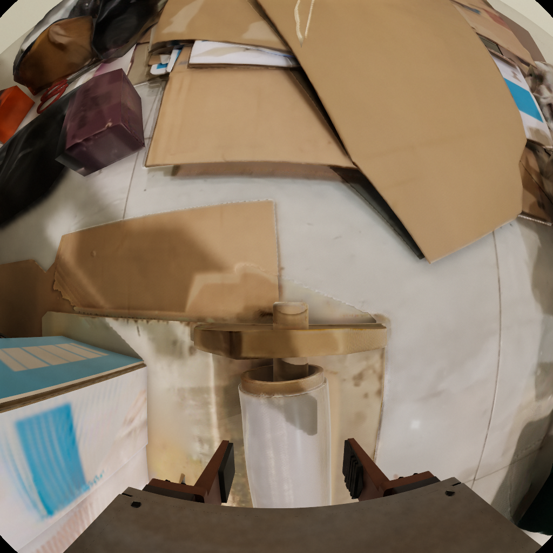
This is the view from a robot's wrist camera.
Give the distance from the end effector fingertips to the white film roll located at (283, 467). (in centimetres) Format: JSON
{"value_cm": 3.2}

In the image, to point at the large cardboard sheet located at (440, 114), up or down for the end effector? Format: JSON
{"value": "up"}

Quick one: is the large cardboard sheet located at (440, 114) leftward of the tool tip? Format: JSON
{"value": false}

How far is the dark purple box located at (109, 96) displaced sideways from the gripper fingers, in centimetres? Format: JSON Count right as positive.
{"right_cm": -23.5}

Is the surface at (371, 121) less than 10 centimetres from where the fingers end? Format: JSON
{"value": false}

